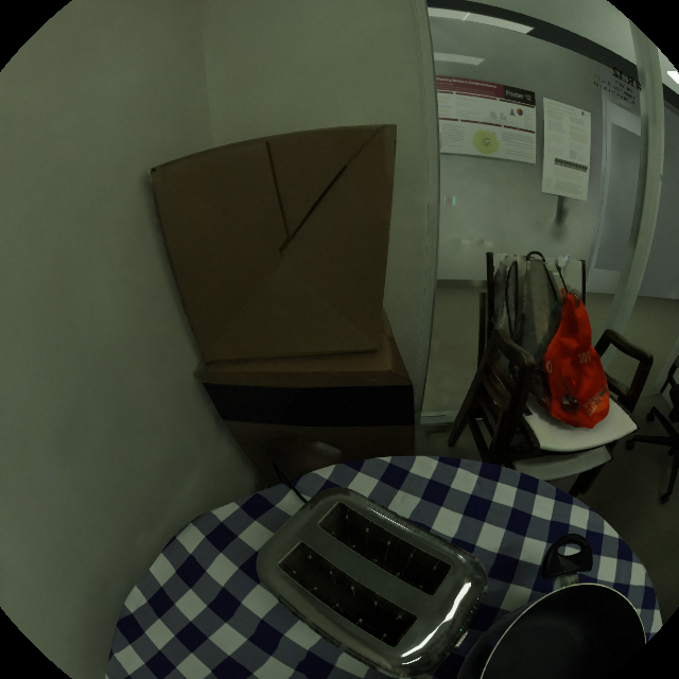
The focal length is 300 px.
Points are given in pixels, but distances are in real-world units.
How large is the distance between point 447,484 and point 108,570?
67.3cm

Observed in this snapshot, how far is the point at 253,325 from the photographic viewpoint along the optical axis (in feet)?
2.399

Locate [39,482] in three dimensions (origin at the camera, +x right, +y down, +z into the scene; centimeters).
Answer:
(-45.7, 21.8, 24.9)

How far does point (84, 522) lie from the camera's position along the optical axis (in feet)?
1.027

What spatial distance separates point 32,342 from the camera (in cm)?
27.5

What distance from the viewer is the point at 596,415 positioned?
650mm

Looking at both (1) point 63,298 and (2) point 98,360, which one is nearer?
(1) point 63,298

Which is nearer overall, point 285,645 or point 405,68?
point 285,645

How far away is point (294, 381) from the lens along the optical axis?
720mm

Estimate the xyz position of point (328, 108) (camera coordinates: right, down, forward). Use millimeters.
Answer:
(-34, -710, 725)

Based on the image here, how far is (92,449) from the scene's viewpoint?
38.1 cm

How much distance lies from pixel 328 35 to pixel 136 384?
1.105 meters

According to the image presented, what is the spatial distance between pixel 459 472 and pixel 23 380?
73.3 cm

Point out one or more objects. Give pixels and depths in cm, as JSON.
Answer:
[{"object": "orange bag", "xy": [579, 365], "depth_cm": 78.6}, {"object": "office chair", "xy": [629, 445], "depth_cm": 101.9}, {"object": "silver toaster", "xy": [383, 594], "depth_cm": 18.9}, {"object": "wooden chair", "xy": [483, 381], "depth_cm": 91.0}]

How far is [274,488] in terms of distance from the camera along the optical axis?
47.8 cm

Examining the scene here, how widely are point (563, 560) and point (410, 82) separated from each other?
1.141 metres

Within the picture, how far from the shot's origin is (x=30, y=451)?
24.6cm

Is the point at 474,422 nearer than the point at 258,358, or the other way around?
the point at 258,358
